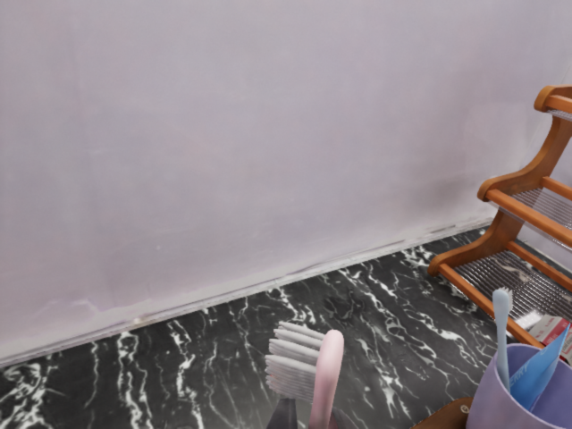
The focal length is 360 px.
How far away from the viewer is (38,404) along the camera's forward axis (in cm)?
38.2

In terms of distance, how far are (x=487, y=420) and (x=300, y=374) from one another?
0.33 m

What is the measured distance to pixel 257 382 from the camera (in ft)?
1.39

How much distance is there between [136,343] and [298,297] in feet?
0.75

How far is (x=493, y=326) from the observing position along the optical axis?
0.52 metres

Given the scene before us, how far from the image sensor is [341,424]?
0.312ft

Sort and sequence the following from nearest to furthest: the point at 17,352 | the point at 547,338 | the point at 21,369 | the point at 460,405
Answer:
the point at 460,405
the point at 21,369
the point at 17,352
the point at 547,338

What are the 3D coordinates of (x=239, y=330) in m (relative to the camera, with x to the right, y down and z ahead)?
(-0.062, 0.156, 0.481)

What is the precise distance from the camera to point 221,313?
502mm

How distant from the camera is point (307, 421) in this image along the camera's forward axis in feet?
1.28

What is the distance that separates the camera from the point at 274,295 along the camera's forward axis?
53.8cm

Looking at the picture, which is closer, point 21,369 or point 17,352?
point 21,369

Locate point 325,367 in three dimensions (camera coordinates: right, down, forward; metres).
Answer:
(0.008, 0.031, 0.073)

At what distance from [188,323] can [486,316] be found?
0.44 meters

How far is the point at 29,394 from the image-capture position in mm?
390

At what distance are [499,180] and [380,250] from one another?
9.05 inches

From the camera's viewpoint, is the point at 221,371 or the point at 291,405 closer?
the point at 291,405

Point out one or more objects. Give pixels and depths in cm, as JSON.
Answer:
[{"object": "pink toothbrush", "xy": [315, 357], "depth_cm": 7.6}, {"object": "light blue toothbrush", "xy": [502, 314], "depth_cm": 29.2}, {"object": "blue toothpaste tube", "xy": [546, 362], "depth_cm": 27.9}]
